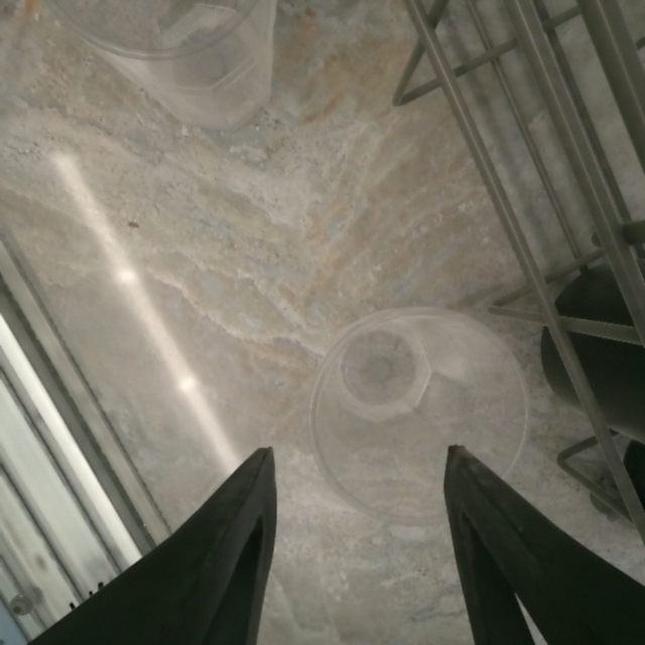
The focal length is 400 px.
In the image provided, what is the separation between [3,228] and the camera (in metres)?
0.234

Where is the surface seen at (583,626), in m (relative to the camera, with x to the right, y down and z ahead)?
(0.028, 0.032, 0.042)

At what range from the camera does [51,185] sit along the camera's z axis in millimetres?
220

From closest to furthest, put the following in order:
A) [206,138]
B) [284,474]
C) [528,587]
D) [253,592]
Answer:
[528,587] → [253,592] → [206,138] → [284,474]

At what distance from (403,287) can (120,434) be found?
0.648 ft

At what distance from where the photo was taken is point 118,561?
24.8 cm

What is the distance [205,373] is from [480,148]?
0.181 meters

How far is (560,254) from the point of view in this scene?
0.231 metres

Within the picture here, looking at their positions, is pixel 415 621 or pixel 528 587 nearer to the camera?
pixel 528 587

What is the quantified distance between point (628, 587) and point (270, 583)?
0.248 m

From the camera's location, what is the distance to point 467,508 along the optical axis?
78mm

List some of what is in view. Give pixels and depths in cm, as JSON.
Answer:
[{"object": "grey wire dish rack", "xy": [623, 73], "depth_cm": 6.9}, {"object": "clear cup", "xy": [380, 383], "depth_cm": 22.6}]

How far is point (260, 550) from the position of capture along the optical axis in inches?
3.21

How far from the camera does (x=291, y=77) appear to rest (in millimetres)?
218

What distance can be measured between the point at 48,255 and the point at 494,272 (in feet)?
0.838

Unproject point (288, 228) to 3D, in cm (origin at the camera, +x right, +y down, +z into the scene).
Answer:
(-1.9, -5.4, 22.5)

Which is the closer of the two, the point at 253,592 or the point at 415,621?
the point at 253,592

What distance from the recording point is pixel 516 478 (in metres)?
0.244
